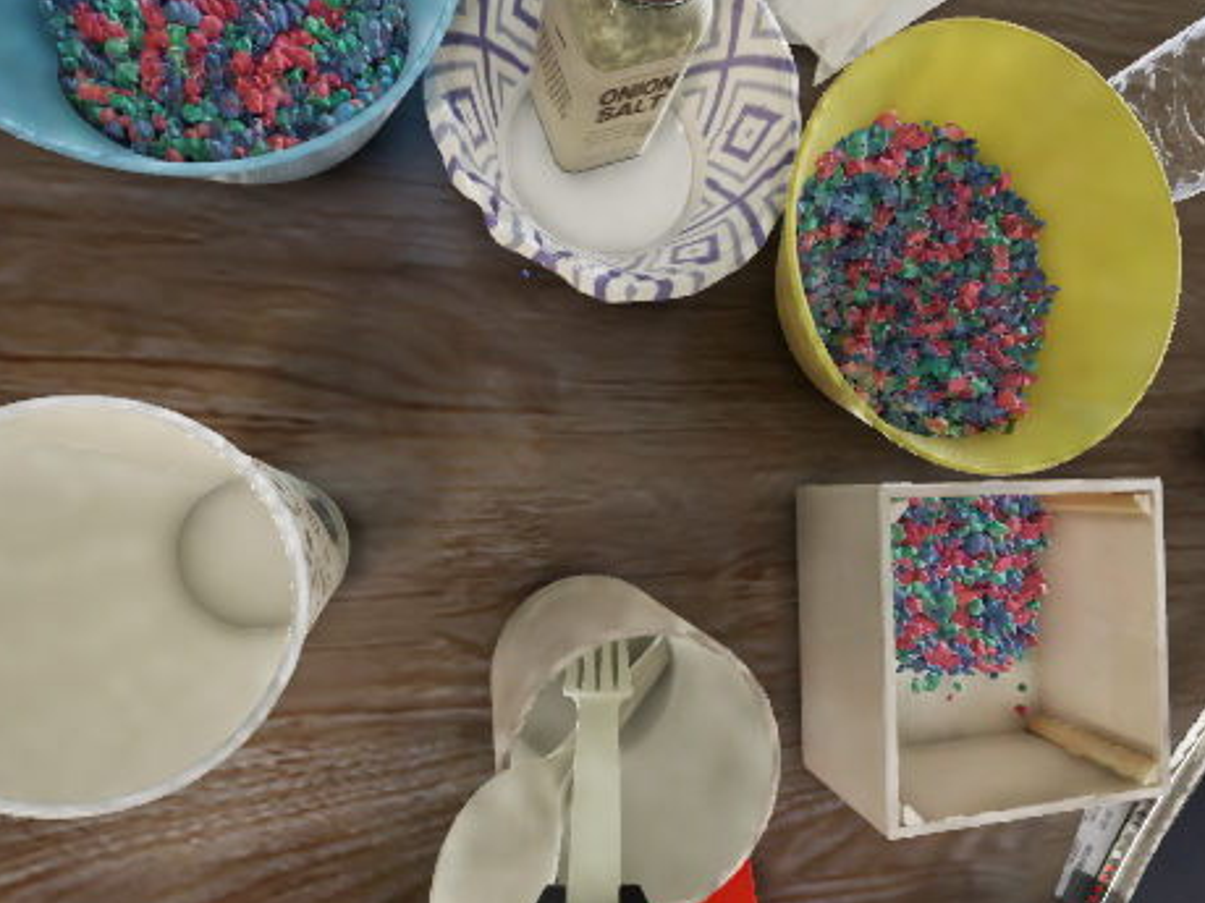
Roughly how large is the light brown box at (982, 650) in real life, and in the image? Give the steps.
Actual size ≈ 13.2 cm
Edges: (978, 481), (988, 823)
Size in the image = sqrt((988 - 978)^2 + (823 - 481)^2) = 342 px
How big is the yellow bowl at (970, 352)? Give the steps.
Actual size ≈ 17.5 cm
Edges: (949, 468), (1015, 24)
Size in the image = sqrt((1015 - 949)^2 + (468 - 24)^2) = 449 px
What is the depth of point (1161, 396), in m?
0.327
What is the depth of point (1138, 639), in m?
0.253
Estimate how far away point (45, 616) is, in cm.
16.4
